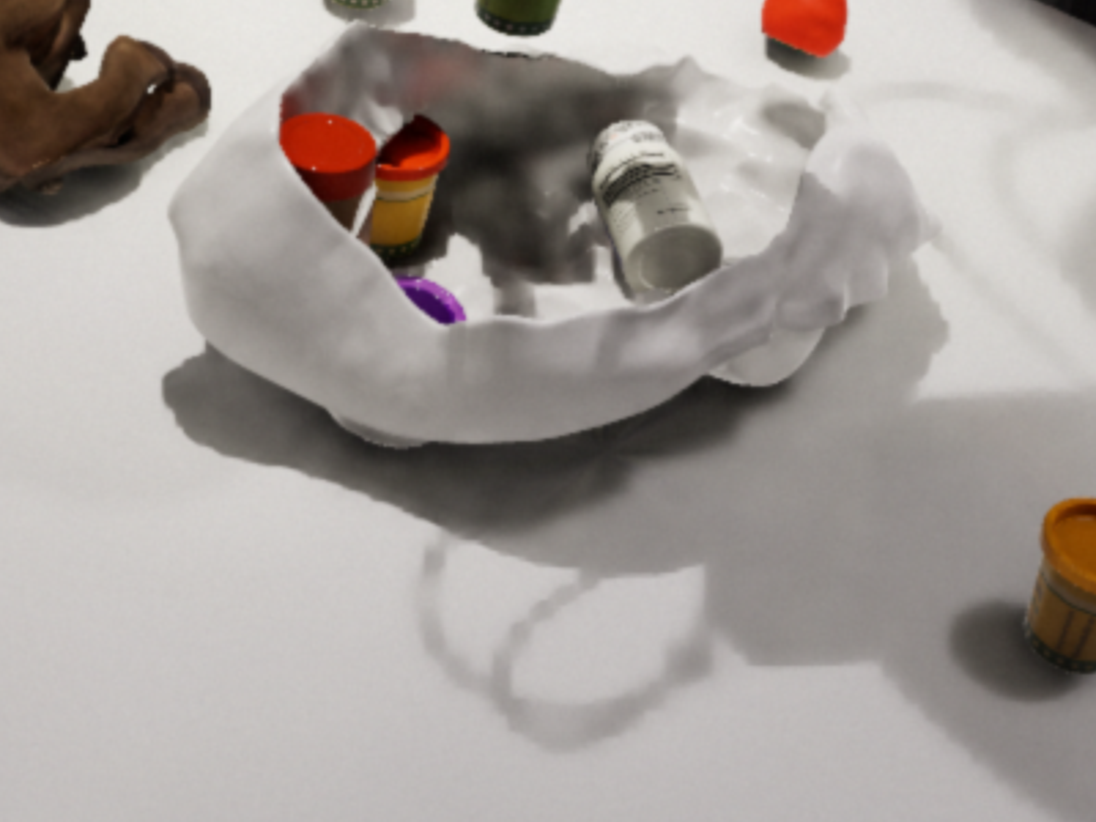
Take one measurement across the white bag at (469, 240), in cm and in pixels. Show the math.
Actual size ~ 31.0 cm
Edges: (167, 220), (890, 269)
Apparent size = sqrt((890 - 167)**2 + (269 - 220)**2) = 725 px
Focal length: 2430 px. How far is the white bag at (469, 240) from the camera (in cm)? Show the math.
Depth = focal length * actual size / apparent size = 2430 * 31.0 / 725 = 103.9 cm
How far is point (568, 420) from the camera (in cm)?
95.8
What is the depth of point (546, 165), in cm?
117.8
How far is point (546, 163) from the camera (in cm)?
118.0
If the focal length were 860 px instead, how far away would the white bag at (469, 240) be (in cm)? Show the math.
Depth = focal length * actual size / apparent size = 860 * 31.0 / 725 = 36.8 cm
